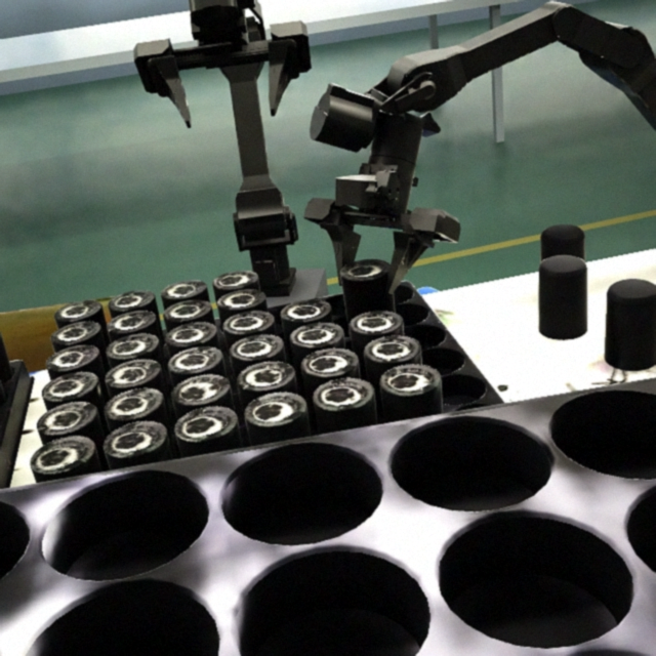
How far from the black cylinder located at <563, 270> is pixel <522, 293>?
A) 0.284 meters B) 0.172 meters C) 0.470 meters D) 0.777 meters
B) 0.172 meters
Quick sanity check: the black cylinder located at <563, 270> more than 0.55 meters out from the camera?
A) No B) Yes
B) Yes
Is pixel <521, 625> nearer than 0.2 meters to the camera or not?
A) No B) Yes
A) No
Pixel <551, 28>: less than 3 meters from camera?
A) Yes B) No
A) Yes
Is pixel <608, 542> in front of pixel <522, 293>, as seen from the camera?
A) No B) Yes
B) Yes
What's the distance from my viewpoint to pixel <179, 362>?
A) 0.981 meters B) 1.931 meters
A) 0.981 meters
Compute the depth of pixel <66, 508> in camera coordinates.
A) 0.096 meters B) 0.357 meters C) 0.688 meters D) 0.185 meters
B) 0.357 meters
Not the pixel distance, the real one: how far is pixel <608, 542> from pixel <66, 508>?
A) 0.209 meters B) 0.071 meters C) 0.122 meters
A) 0.209 meters
